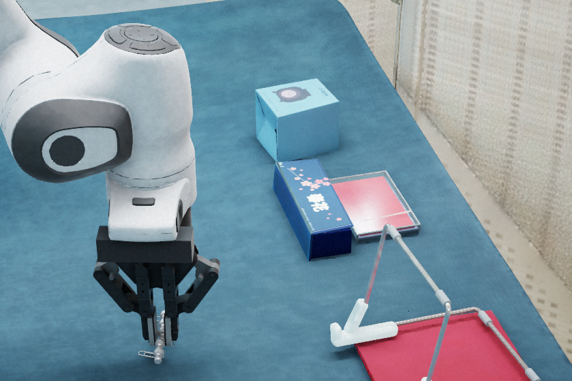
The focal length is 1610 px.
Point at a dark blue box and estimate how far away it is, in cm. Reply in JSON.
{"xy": [324, 206], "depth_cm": 186.7}
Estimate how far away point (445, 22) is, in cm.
219.6
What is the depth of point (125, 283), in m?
1.651
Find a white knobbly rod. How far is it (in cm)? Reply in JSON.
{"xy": [159, 345], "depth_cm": 165.8}
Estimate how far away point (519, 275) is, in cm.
230.3
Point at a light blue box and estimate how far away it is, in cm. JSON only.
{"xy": [292, 127], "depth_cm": 200.4}
